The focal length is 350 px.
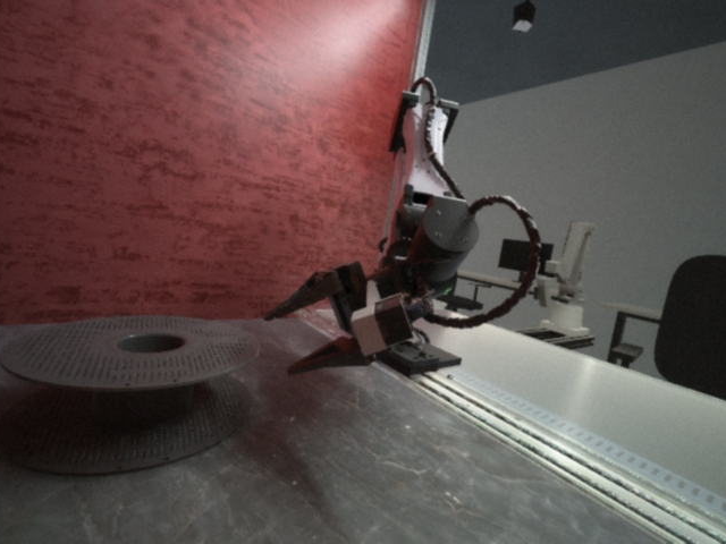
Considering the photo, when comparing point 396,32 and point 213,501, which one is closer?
point 213,501

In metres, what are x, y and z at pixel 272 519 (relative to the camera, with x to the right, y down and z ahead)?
(-0.061, 0.169, 0.243)

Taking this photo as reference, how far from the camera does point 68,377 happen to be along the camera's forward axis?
26.3cm

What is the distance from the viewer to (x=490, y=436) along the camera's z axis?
0.387 metres

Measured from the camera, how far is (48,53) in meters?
0.548

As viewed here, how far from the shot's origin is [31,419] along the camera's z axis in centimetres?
31.4

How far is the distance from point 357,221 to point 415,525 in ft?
2.434

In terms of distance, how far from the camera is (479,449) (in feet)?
1.177

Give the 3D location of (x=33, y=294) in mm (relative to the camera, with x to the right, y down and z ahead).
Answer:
(-519, 35, 588)

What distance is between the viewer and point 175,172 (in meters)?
0.667

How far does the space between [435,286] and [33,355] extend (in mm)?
356

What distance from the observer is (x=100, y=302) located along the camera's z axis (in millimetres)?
639

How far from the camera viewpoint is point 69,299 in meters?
0.615

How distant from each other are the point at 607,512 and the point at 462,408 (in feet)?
0.607

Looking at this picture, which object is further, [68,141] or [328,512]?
[68,141]

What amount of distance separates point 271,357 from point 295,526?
1.024 ft

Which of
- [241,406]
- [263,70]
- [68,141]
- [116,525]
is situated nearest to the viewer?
[116,525]
